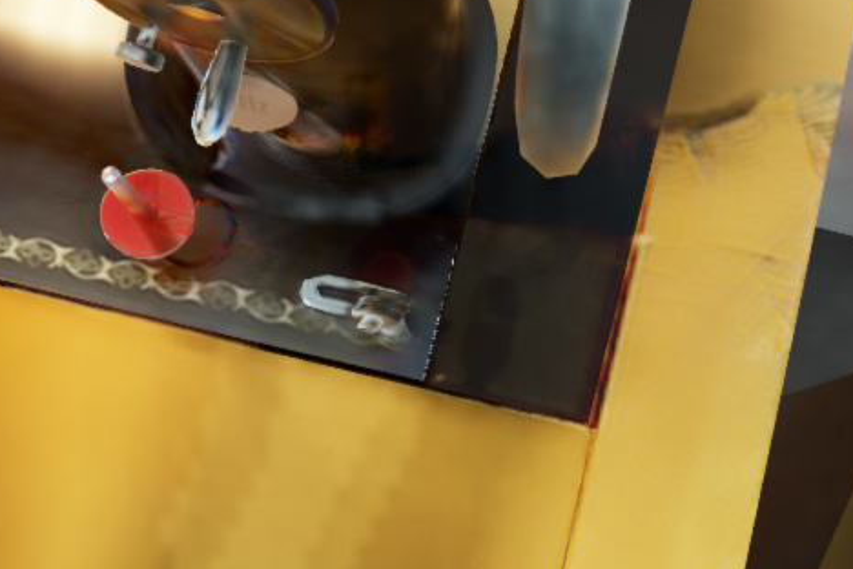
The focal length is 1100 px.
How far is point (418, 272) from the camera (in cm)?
32.2
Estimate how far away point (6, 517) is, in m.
0.318
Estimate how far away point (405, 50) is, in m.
0.238
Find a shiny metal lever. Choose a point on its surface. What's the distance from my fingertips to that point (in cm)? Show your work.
Where the fingertips would meet: at (442, 297), depth ≈ 13.3 cm
Shiny metal lever: at (217, 79), depth ≈ 22.8 cm
Ahead = object depth - fingertip depth = 22.8 - 13.3 = 9.5 cm
Right of the fingertips ≈ -4.5 cm
Down from the fingertips ≈ -5.1 cm
Total distance = √(ahead² + right² + down²) = √(9.5² + (-4.5)² + (-5.1)²) = 11.7 cm
